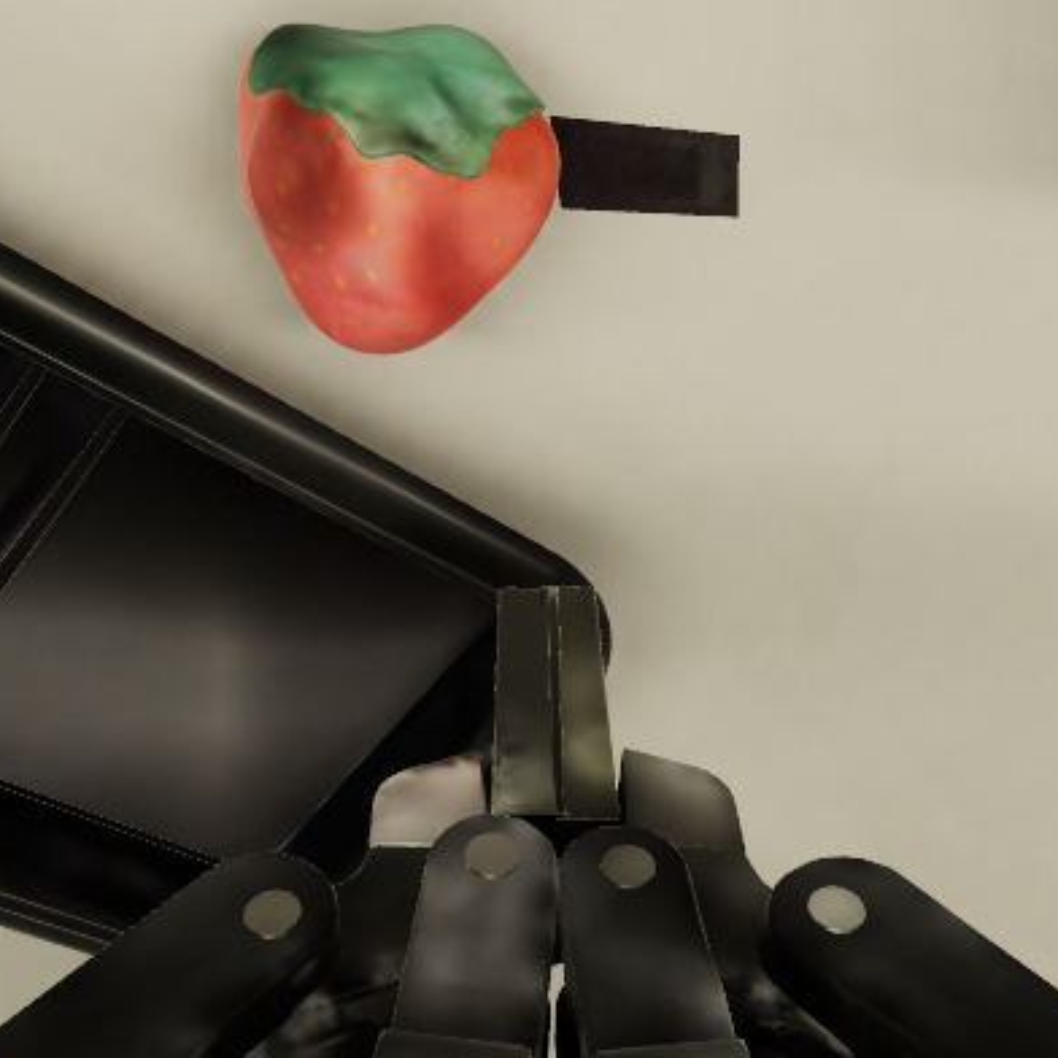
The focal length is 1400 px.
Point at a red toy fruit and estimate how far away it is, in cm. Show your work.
Pixel: (433, 160)
Endpoints: (399, 26), (399, 353)
Size in pixels = 353 - 26 = 327 px
Real size ≈ 5.4 cm
Distance from the camera = focal length · real size / size in pixels = 1400 · 5.4 / 327 = 23.1 cm
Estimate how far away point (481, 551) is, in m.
0.28
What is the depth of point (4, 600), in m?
0.30
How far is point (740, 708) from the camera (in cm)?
36.0
